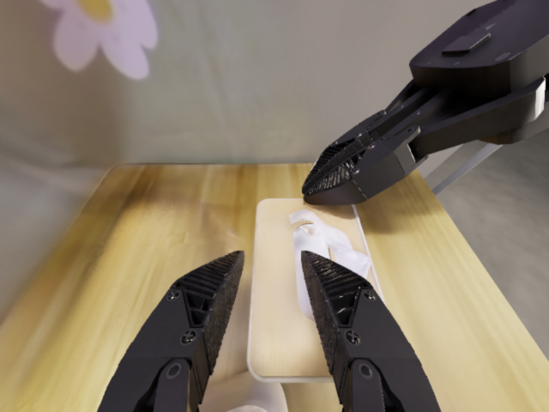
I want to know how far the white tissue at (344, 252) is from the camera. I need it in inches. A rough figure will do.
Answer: Roughly 6in.
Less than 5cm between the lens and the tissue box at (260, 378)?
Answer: no
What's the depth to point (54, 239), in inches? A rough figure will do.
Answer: About 10in from the camera.
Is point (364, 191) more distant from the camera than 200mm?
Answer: no
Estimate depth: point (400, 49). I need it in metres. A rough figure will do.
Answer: I'd say 0.24m.
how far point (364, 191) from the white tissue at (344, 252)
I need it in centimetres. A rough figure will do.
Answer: Roughly 5cm in a straight line.
